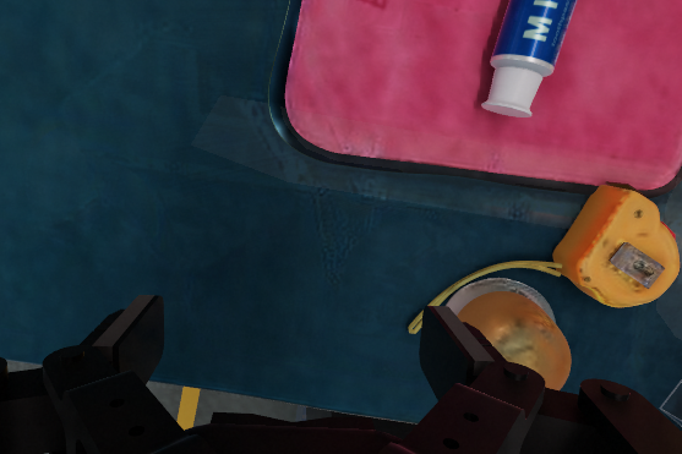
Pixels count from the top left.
Along the gripper's pointing direction, the toothpaste tube at (527,29) lies ahead of the fingertips by 135 mm.
The orange tape measure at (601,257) lies ahead of the gripper tips, along the gripper axis, by 141 mm.
Pointing the fingers straight at the toothpaste tube at (527,29) calls for a shift of 138 mm to the right and 122 mm up.
The sideways correction needed to align the end effector with the orange tape measure is 203 mm to the right.
In this image, the depth of pixel (617,288) is roughly 296 mm.
